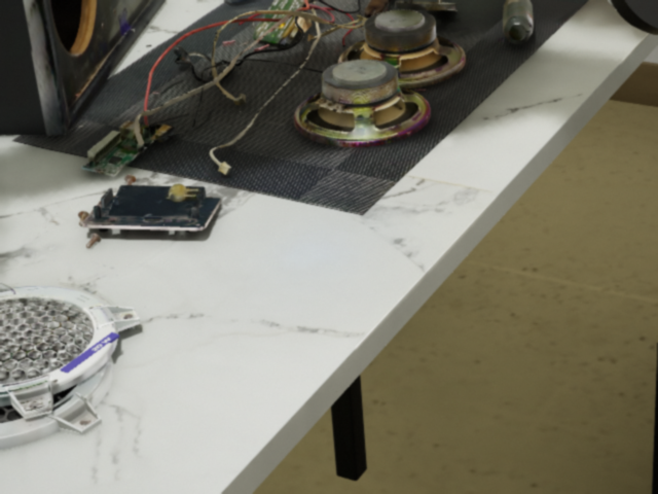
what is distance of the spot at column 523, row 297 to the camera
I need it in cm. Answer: 236.1
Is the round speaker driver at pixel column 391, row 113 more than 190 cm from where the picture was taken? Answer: no
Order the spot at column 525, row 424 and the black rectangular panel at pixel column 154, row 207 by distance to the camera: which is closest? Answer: black rectangular panel at pixel column 154, row 207
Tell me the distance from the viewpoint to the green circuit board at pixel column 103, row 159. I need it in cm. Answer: 104.2
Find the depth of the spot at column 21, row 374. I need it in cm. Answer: 82.2
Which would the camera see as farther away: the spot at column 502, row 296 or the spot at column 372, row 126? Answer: spot at column 502, row 296
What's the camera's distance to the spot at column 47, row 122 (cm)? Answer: 108.3
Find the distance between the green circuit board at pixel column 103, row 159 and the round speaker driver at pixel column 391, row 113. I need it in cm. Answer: 19.0
